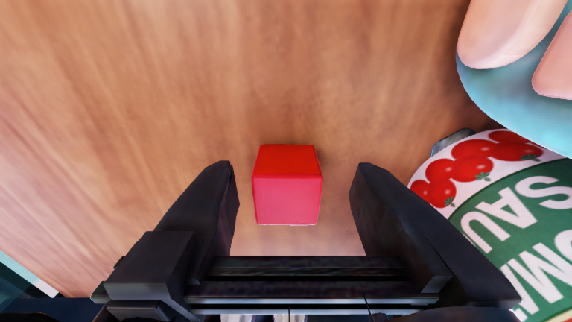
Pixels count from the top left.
[request] Say how far the red block at pixel 294,192 is from the spot at 146,152. I need it in centimeters. Use a full sentence.
[reply] Measured in 3D, the distance from the red block at pixel 294,192 to the spot at 146,152 is 8.6 cm.
[request] Under 6 cm from the camera, the spot at 77,237? (Y/N)
[reply] N.
[request] how far apart the spot at 275,156 and the spot at 76,45
I need it in centimeters. Use a full sentence.
[reply] The 3D distance between the spot at 275,156 and the spot at 76,45 comes to 9.3 cm.
[request] Give me the depth of the red block at pixel 294,192. I need it in centimeters. Use a full sentence.
[reply] The depth of the red block at pixel 294,192 is 7.5 cm.
[request] How much distance separates the camera from the spot at 146,152 in centimeters? Use a full sentence.
[reply] Looking through the camera, the spot at 146,152 is about 9.9 cm away.
